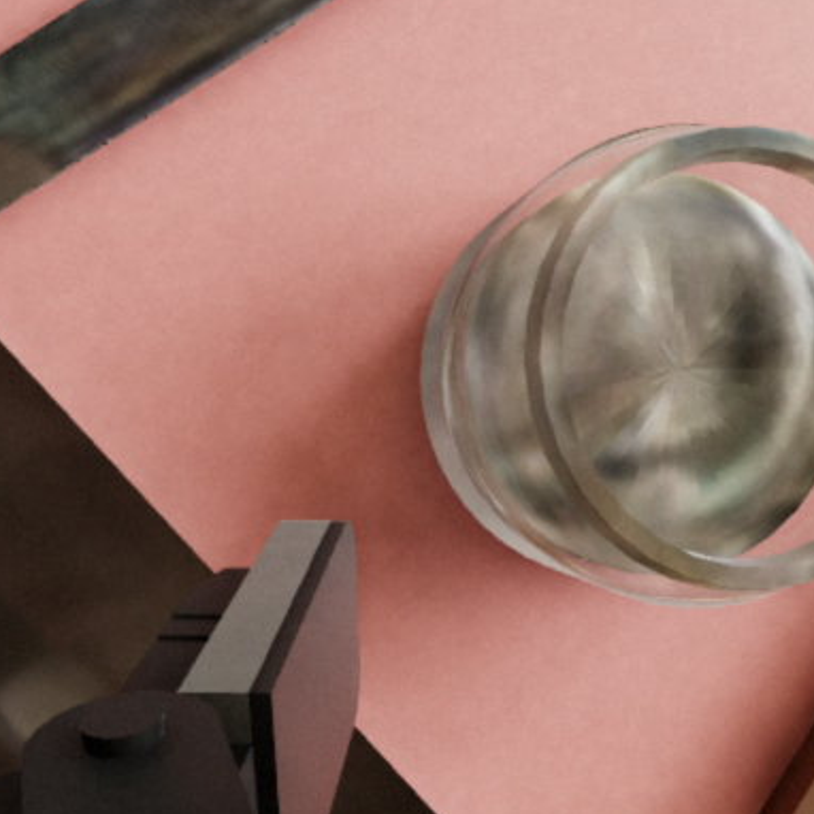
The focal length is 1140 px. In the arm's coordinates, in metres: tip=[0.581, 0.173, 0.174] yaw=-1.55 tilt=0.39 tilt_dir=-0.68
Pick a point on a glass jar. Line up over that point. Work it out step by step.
Glass jar: pixel (563, 506)
Spot straight below the gripper: (439, 537)
Gap right in the picture ≈ 0.008 m
Gap up in the picture ≈ 0.008 m
Picture right, in the arm's axes = (cos(yaw), sin(yaw)) = (cos(-1.55), sin(-1.55)) = (0.021, -1.000)
Picture up, in the arm's axes = (-sin(yaw), cos(yaw)) = (1.000, 0.021)
Move = gap right * picture right + gap up * picture up = 0.008 * (0.021, -1.000) + 0.008 * (1.000, 0.021) = (0.008, -0.008) m
Target = tip + move = (0.581, 0.173) + (0.008, -0.008) = (0.589, 0.165) m
Distance to move = sqrt(0.008^2 + (-0.008)^2) = 0.011 m
Already lined up (within 0.02 m)? 0.011 < 0.02, so yes
